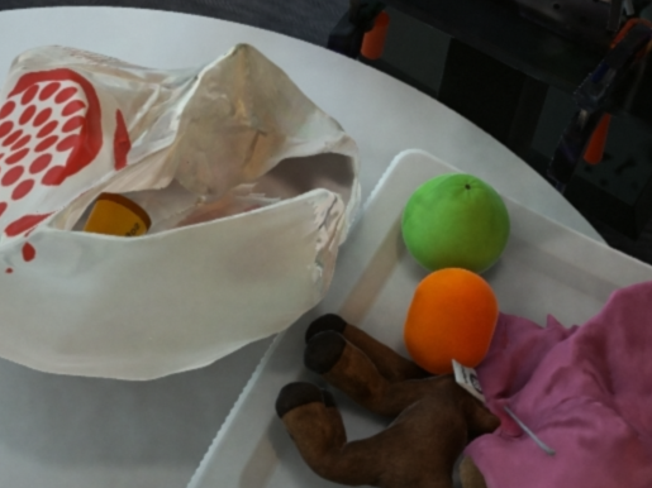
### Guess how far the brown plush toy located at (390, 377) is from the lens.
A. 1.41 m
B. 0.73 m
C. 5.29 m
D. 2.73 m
A

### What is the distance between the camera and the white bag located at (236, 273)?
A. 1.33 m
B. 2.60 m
A

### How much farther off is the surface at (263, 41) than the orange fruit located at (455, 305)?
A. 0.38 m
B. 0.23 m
A

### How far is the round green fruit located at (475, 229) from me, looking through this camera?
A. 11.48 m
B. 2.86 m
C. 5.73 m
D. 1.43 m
D

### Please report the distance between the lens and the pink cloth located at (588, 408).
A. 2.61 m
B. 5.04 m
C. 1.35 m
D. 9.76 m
C

